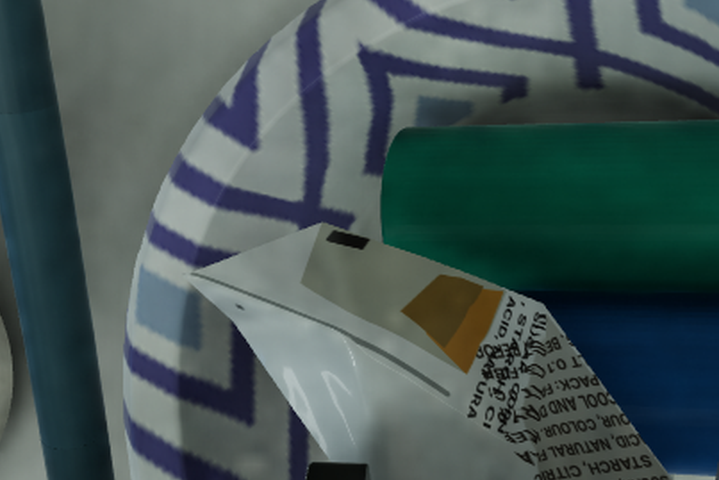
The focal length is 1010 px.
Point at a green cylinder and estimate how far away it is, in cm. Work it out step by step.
Location: (575, 195)
Edges: (568, 123), (568, 290)
Span in pixels = 290 − 123 = 167 px
Actual span ≈ 2.7 cm
Depth = focal length × actual span / span in pixels = 1010 × 2.7 / 167 = 16.3 cm
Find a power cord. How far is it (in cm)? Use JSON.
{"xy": [31, 132], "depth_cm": 11.3}
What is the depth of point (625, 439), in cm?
12.8
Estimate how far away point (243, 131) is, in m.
0.164
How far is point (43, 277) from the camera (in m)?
0.120
